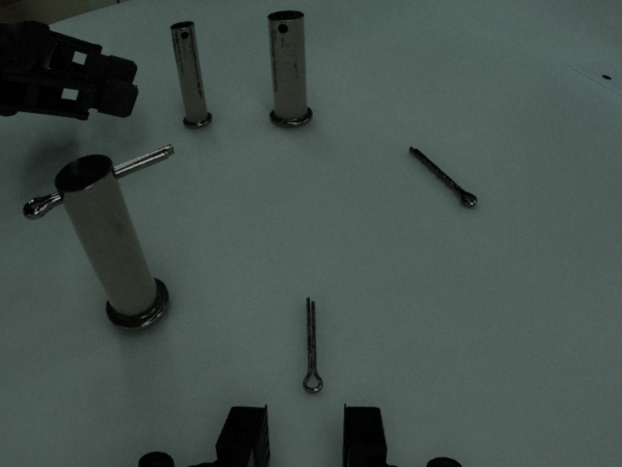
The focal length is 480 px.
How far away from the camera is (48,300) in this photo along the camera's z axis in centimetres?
18.0

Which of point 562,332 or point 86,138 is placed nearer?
point 562,332

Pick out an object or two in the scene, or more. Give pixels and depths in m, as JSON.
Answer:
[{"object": "thick silver metal pin", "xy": [105, 229], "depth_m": 0.139}, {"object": "thin silver metal pin", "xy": [186, 49], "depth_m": 0.243}, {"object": "silver cotter pin", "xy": [161, 157], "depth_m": 0.146}]

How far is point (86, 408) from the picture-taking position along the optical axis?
0.144 meters

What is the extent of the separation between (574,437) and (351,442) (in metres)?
0.087

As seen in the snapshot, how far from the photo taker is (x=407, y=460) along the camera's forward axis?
129 millimetres

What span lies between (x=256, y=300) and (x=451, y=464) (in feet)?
0.353

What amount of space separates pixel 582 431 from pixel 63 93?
398 mm

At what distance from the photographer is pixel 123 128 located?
28.4 centimetres

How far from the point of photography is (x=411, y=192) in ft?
0.732

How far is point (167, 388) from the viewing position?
151mm

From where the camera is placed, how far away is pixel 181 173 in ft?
0.795

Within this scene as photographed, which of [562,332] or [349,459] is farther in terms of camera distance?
[562,332]

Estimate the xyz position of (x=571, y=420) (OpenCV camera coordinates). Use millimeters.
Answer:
(86, 62, 133)

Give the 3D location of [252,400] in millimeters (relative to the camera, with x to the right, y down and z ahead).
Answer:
(-19, 54, 147)

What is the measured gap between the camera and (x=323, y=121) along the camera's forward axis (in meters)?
0.276

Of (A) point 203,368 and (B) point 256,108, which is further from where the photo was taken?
(B) point 256,108

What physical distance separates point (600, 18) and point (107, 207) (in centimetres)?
62.4
